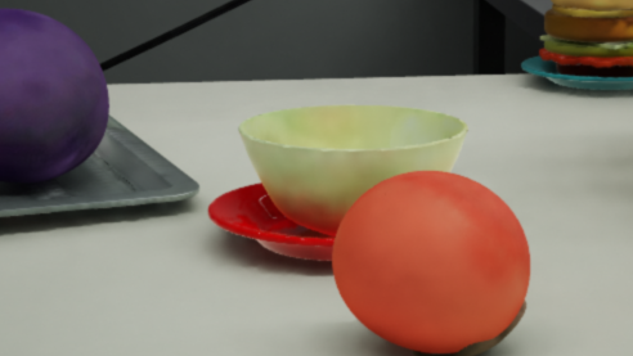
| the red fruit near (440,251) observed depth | 380 millimetres. |
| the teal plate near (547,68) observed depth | 861 millimetres. |
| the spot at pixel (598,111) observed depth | 761 millimetres. |
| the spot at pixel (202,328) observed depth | 436 millimetres. |
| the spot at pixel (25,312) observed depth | 454 millimetres. |
